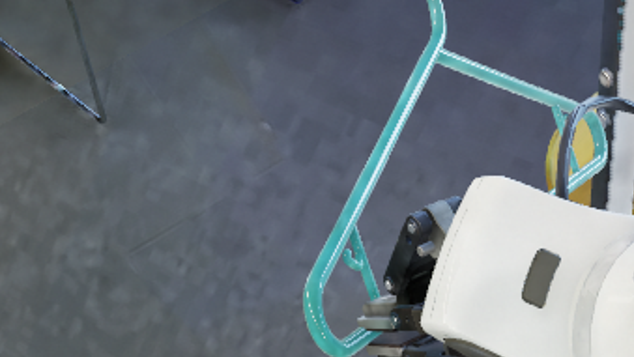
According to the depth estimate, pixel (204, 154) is 2.58m from the camera.
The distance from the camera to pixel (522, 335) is 0.54m.
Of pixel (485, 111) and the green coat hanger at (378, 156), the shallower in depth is the green coat hanger at (378, 156).
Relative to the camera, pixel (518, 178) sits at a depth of 2.47m.
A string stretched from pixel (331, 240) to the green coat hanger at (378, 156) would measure 0.07m.
